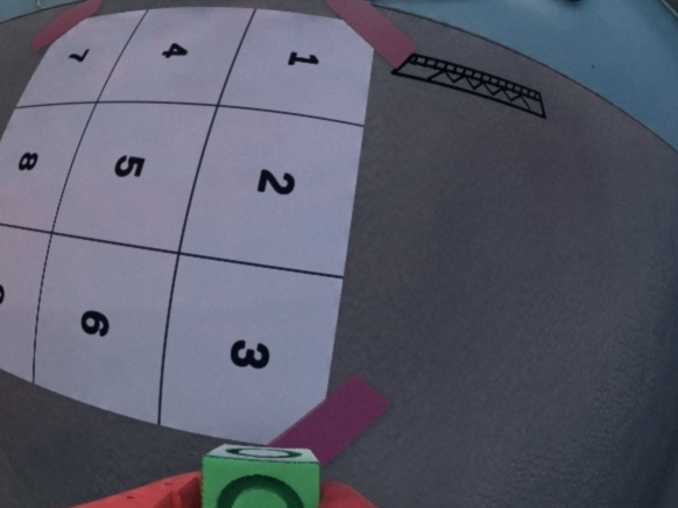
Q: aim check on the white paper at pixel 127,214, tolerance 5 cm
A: nope
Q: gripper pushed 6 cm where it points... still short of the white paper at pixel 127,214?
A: nope
